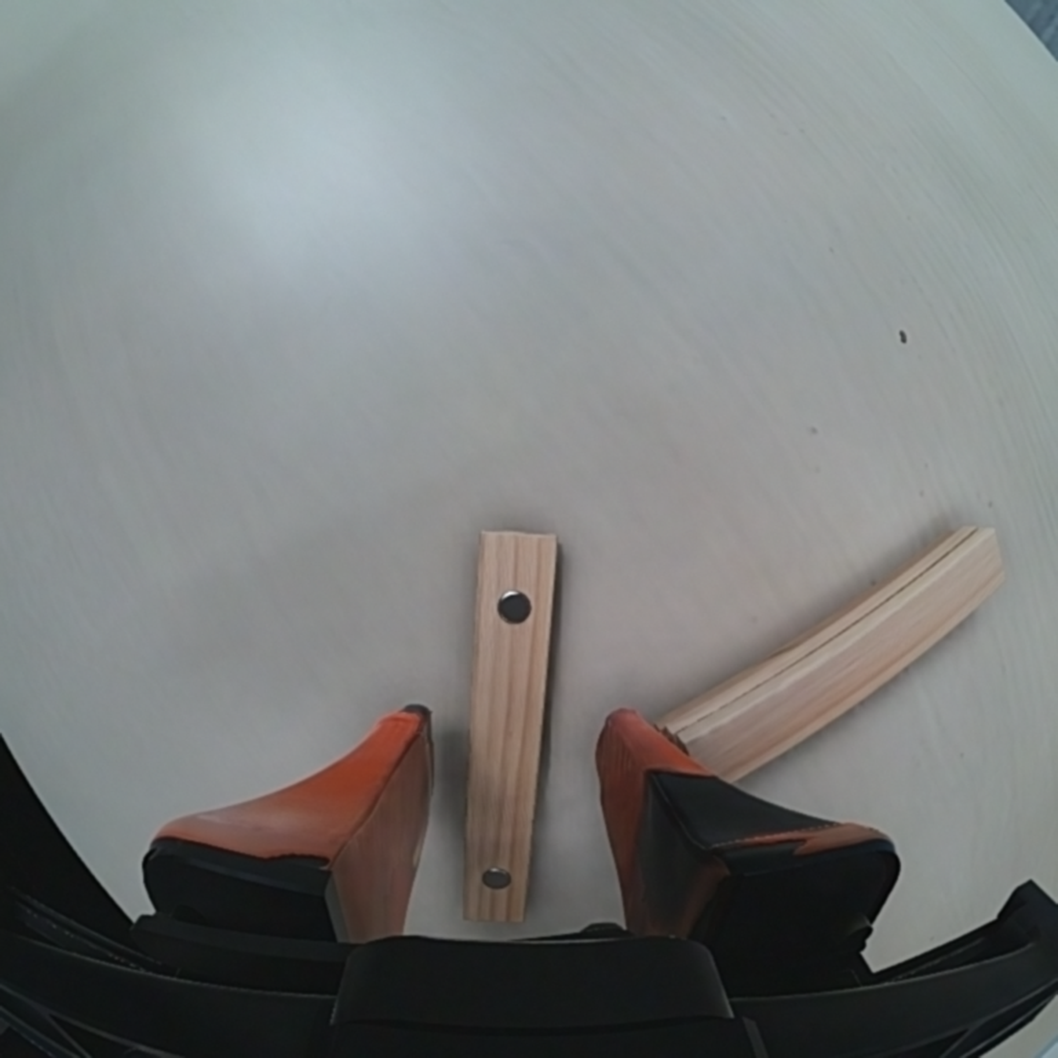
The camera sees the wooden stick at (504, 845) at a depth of 4.7 inches.
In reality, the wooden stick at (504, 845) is 0.7 inches wide.
